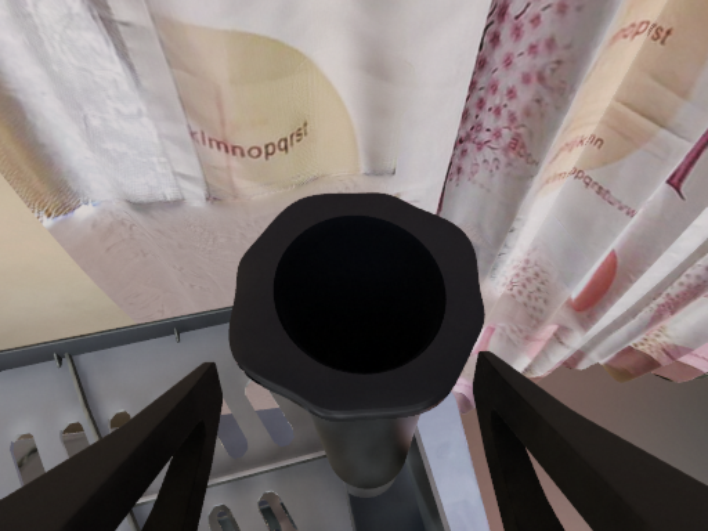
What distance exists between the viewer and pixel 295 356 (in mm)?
75

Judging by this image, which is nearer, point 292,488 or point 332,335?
point 332,335

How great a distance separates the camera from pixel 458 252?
0.09 meters

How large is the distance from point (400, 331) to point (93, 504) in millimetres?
76

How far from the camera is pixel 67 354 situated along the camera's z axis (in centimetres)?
17.8

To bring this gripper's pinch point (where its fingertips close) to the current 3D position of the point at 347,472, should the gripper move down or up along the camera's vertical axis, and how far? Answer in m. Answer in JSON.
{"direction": "down", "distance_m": 0.036}

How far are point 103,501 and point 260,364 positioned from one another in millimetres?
30

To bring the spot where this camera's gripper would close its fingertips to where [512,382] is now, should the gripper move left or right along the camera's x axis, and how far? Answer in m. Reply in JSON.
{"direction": "right", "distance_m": 0.036}

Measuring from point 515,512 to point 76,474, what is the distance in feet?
0.28

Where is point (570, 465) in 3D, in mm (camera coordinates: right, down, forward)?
(35, 32, 69)

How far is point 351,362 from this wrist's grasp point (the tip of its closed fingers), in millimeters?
22

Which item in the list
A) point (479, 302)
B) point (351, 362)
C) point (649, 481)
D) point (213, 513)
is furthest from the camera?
point (213, 513)

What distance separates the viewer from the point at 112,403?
172 mm

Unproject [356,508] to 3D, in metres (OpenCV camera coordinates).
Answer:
(0.001, 0.095, 0.169)

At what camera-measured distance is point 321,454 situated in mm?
158

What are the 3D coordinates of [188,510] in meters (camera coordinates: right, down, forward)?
(-0.037, 0.055, 0.096)

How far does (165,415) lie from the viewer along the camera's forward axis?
0.09 metres

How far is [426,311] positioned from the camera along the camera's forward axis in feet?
0.32

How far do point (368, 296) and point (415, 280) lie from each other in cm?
1.9

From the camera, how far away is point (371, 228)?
9.1 centimetres

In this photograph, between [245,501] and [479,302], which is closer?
[479,302]

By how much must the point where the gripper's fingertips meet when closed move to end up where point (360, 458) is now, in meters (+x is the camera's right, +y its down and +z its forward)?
(0.004, 0.023, 0.000)

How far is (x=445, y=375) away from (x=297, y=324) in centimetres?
3.7

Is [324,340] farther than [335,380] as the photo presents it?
Yes

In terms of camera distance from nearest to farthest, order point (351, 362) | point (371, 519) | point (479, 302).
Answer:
1. point (479, 302)
2. point (351, 362)
3. point (371, 519)

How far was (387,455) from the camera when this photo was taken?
0.12m

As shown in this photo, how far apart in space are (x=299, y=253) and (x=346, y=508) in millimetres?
111
